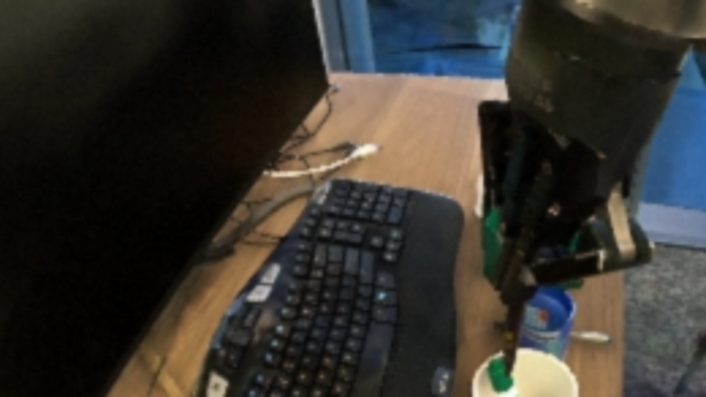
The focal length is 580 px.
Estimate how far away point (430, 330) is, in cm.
62.4
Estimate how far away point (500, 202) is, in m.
0.306
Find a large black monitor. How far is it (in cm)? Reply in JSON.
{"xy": [177, 28], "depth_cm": 53.6}
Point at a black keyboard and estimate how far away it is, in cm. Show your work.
Pixel: (329, 322)
Edges: (222, 318), (453, 375)
Size in pixels = √((453 - 222)² + (375 - 318)²) = 238 px
Physical size ≈ 25.5 cm
Distance from the camera = focal length × physical size / size in pixels = 580 × 25.5 / 238 = 62.1 cm
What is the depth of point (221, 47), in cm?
61.4
